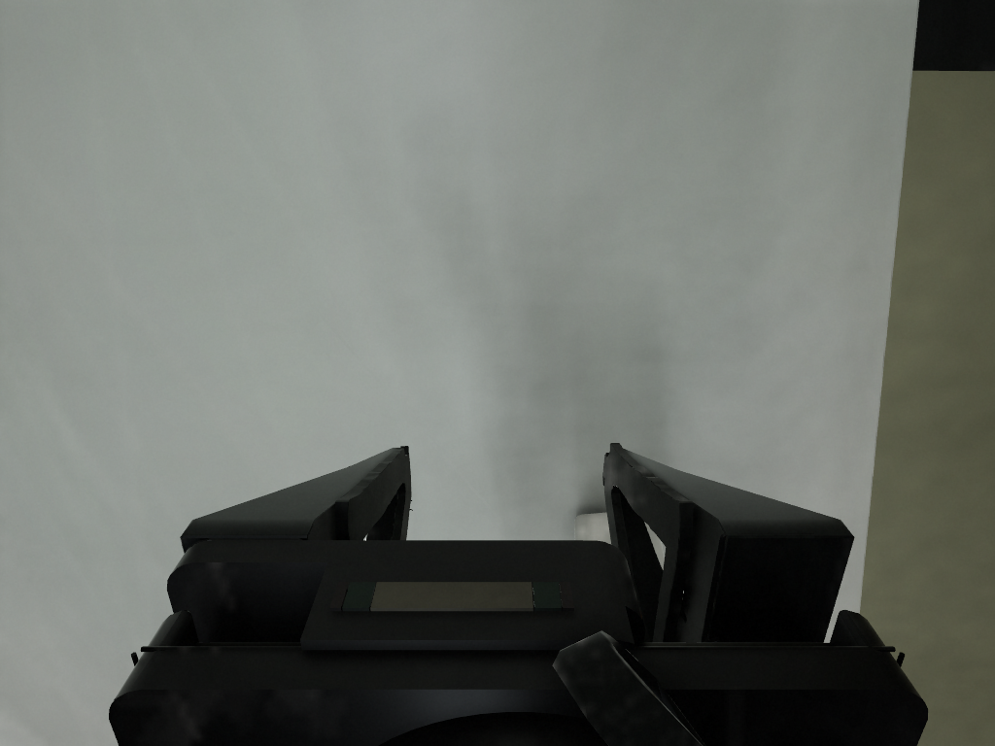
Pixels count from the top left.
| distance, fingertips to pixel (99,153) | 18 centimetres |
| pixel (886,194) vert. offset from the gripper axis, wrist cam | up by 7 centimetres |
| pixel (5,422) approach depth from the fingertips | 9 centimetres |
| fingertip-to-pixel (5,422) lateral offset | left by 22 centimetres |
| TCP lateral offset to pixel (886,194) | right by 13 centimetres |
| fingertip advance needed to reach pixel (886,194) | 6 centimetres |
